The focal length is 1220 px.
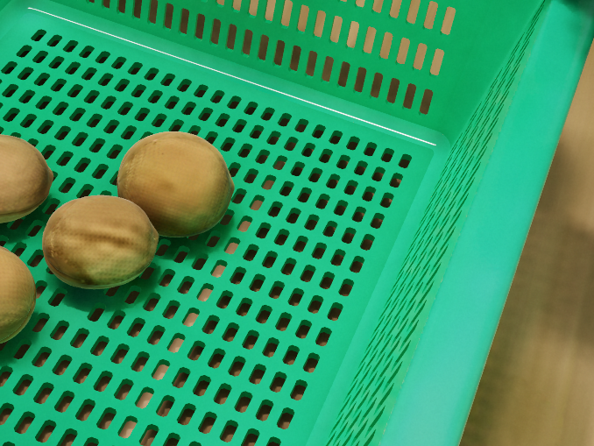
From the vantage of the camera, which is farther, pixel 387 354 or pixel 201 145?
pixel 201 145

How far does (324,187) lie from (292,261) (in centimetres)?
3.9

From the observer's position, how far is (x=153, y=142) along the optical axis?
1.323 feet

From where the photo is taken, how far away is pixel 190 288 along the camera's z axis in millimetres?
407

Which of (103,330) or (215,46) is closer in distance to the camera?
(103,330)

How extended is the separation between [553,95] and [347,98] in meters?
0.148

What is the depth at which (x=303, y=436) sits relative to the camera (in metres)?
0.373

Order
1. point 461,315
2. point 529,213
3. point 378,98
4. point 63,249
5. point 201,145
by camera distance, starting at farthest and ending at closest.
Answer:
point 378,98, point 201,145, point 63,249, point 529,213, point 461,315

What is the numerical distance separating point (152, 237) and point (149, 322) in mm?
27

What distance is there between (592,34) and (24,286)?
0.612 ft

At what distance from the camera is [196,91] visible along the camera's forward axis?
1.572 ft

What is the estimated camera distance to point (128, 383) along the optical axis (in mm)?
381

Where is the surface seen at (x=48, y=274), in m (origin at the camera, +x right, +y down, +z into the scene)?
(-0.082, 0.017, 0.403)

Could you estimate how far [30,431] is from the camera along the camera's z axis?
36.2cm

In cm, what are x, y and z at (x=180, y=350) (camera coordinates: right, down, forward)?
(-3.7, 4.1, 38.9)

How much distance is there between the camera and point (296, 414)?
0.378 meters

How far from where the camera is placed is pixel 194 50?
1.601 ft

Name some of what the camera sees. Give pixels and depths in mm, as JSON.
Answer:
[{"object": "green plastic basket", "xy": [505, 125], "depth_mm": 328}]
